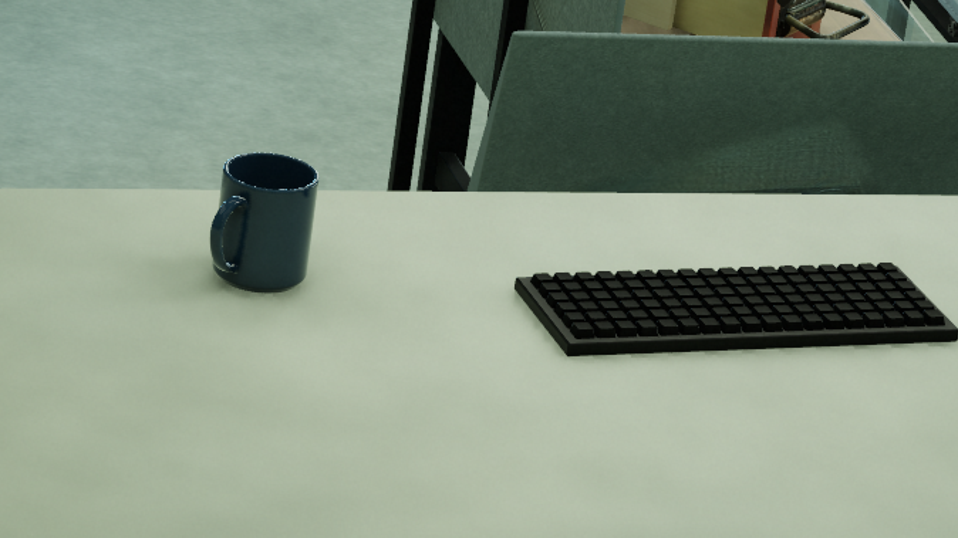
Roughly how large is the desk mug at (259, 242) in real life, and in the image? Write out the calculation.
Physical size: about 12.1 cm
Endpoints: (253, 292), (271, 153)
Size in the image = sqrt((271 - 253)^2 + (292 - 153)^2) = 140 px
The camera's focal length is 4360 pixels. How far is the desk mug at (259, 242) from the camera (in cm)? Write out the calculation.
Depth = focal length * physical size / size in the image = 4360 * 12.1 / 140 = 376.8 cm
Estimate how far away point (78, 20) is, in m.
6.09
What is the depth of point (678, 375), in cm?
357.7
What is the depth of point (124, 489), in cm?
326.1
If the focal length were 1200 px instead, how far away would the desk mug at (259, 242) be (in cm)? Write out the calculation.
Depth = focal length * physical size / size in the image = 1200 * 12.1 / 140 = 103.7 cm
